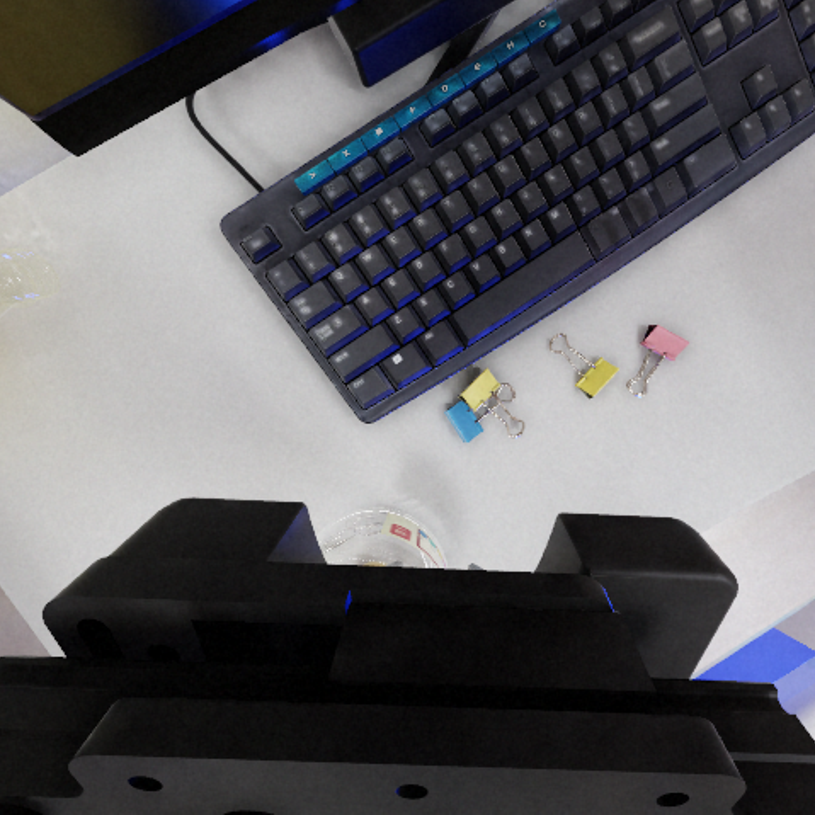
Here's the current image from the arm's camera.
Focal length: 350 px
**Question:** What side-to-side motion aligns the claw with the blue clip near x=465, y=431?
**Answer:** 0.016 metres to the right.

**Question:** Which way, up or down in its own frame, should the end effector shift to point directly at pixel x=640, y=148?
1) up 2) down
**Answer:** 1) up

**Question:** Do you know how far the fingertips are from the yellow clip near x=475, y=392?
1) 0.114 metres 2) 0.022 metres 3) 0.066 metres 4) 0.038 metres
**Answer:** 1) 0.114 metres

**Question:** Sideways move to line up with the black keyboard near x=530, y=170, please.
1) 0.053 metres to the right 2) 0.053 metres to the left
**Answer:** 1) 0.053 metres to the right

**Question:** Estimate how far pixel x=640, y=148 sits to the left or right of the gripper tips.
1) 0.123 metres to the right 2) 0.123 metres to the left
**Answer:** 1) 0.123 metres to the right

